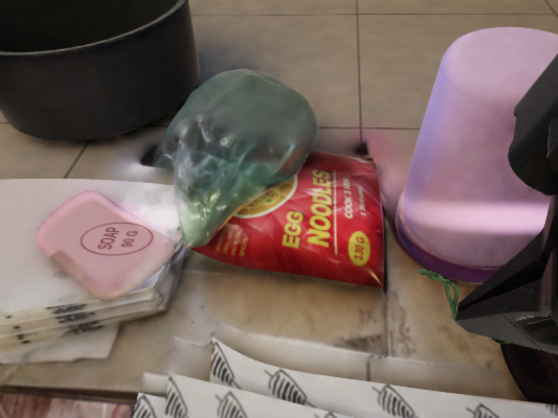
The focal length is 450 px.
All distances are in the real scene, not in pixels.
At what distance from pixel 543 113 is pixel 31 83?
0.453 m

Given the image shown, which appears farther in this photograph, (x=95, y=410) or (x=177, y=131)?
(x=177, y=131)

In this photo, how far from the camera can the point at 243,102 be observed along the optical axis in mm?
412

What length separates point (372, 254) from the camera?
340 millimetres

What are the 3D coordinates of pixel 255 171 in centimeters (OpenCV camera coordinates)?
(-1.8, -3.0, 36.4)

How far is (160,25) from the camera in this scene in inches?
18.11

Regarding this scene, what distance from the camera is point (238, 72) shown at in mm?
455

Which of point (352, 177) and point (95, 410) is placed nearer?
point (95, 410)

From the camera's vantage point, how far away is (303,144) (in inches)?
15.42

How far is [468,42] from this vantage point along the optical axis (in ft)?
0.941

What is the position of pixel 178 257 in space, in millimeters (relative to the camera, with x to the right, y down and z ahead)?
(-80, 39, 365)

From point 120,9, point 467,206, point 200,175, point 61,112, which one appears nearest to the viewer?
point 467,206

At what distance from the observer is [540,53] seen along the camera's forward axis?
0.272m

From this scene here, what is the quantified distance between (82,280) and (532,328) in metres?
0.284

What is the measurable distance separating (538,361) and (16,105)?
514mm

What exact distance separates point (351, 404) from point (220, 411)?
79 millimetres

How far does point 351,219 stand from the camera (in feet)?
1.156
